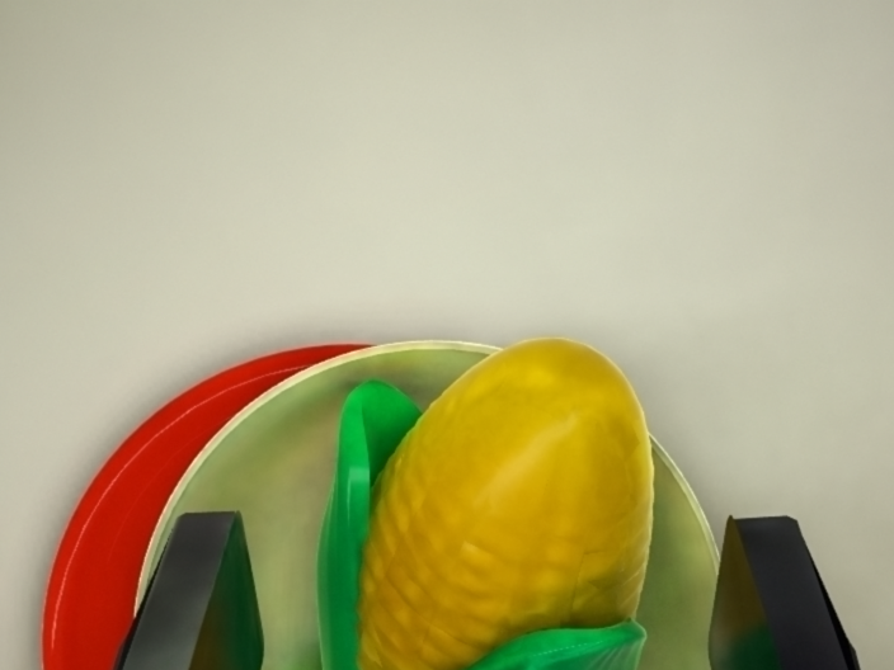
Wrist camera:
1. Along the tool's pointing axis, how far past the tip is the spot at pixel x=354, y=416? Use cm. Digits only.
2.4
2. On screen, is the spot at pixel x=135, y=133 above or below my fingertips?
Above
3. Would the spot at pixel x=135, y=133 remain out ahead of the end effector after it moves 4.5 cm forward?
Yes
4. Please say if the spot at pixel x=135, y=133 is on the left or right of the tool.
left
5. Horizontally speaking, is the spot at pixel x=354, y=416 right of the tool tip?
No
